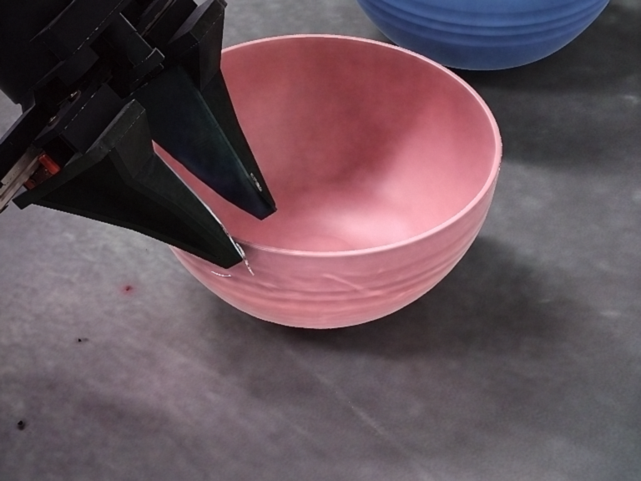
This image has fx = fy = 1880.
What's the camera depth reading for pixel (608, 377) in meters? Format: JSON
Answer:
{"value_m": 0.76}
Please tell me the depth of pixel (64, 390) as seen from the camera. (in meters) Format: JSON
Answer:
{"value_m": 0.75}
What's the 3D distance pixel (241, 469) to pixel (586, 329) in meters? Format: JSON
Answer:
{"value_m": 0.16}
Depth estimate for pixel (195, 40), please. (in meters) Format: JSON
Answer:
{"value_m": 0.68}
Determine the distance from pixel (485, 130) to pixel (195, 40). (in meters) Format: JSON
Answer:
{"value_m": 0.15}
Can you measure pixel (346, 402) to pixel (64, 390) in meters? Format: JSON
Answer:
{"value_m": 0.11}
